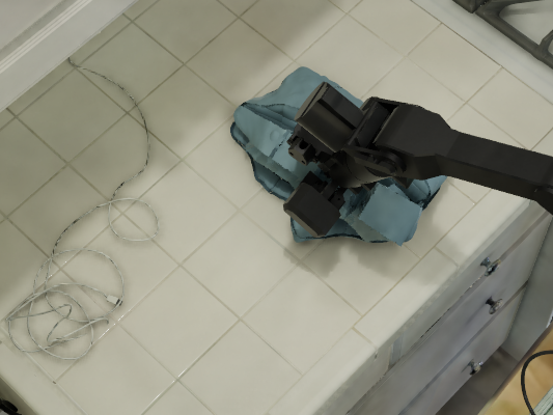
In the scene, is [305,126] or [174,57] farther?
[174,57]

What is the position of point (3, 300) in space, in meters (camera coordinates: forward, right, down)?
(1.580, -0.355, 0.121)

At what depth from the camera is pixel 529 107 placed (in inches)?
66.52

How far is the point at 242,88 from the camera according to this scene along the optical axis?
1717 mm

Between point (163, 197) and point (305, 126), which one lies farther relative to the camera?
point (163, 197)

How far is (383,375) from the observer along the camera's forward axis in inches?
67.93

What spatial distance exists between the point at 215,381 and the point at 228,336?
61 mm

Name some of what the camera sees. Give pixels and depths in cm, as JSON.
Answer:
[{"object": "cable", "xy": [112, 299], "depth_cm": 156.9}, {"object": "stove burner grate", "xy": [538, 51], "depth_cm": 172.2}]

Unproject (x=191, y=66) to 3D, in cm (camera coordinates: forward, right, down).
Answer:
(173.6, -12.2, -20.1)

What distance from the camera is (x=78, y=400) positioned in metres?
1.515

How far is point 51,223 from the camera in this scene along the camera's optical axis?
1.628 metres

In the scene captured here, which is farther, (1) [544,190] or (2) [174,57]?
(2) [174,57]

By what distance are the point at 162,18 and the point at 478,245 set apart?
57.1 cm

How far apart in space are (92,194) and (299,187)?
326mm

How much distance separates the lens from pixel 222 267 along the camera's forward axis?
159.2 centimetres

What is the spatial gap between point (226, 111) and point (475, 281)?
1.472 ft

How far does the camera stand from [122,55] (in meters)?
1.748

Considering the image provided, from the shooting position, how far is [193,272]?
62.60 inches
